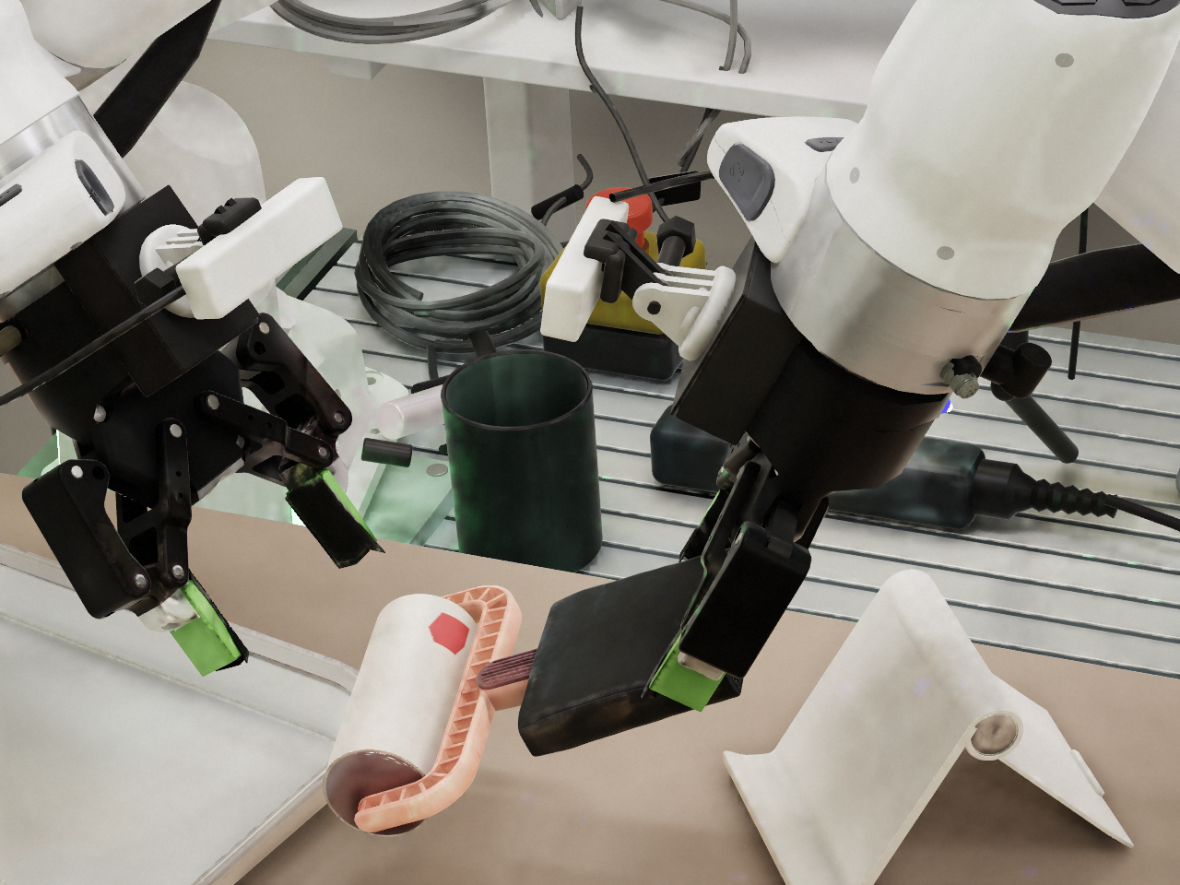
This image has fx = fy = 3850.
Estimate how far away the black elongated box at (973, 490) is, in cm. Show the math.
Actual size ≈ 4.2 cm
Edges: (969, 525), (980, 448)
Size in pixels = √((980 − 969)² + (525 − 448)²) = 78 px
Distance = focal length × actual size / size in pixels = 3850 × 4.2 / 78 = 207.3 cm
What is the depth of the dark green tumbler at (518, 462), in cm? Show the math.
Actual size ≈ 7.8 cm
Edges: (449, 467), (597, 457)
Size in pixels = √((597 − 449)² + (467 − 457)²) = 148 px
Distance = focal length × actual size / size in pixels = 3850 × 7.8 / 148 = 202.9 cm
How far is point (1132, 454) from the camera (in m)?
2.118
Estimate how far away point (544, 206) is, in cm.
237.1
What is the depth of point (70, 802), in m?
1.656
